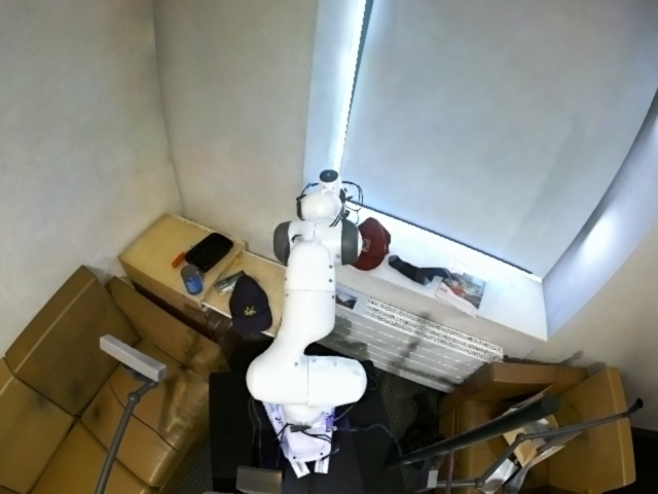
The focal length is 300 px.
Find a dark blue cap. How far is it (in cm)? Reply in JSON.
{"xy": [253, 318], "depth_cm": 115.6}
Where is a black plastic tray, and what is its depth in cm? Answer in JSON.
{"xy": [204, 250], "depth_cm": 135.4}
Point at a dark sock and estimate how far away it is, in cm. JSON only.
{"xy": [421, 274], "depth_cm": 131.5}
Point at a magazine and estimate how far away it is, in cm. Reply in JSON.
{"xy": [473, 286], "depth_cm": 131.9}
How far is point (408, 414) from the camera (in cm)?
159.0
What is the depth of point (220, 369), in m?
1.160
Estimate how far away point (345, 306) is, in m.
1.385
